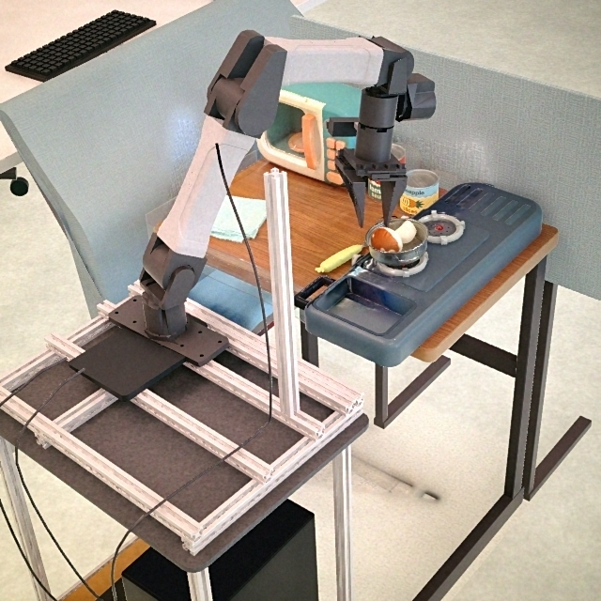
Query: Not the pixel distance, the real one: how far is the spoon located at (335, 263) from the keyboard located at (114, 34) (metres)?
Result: 1.01 m
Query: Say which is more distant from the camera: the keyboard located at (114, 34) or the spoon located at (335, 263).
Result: the keyboard
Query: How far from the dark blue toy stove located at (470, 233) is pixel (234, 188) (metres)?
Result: 0.47 m
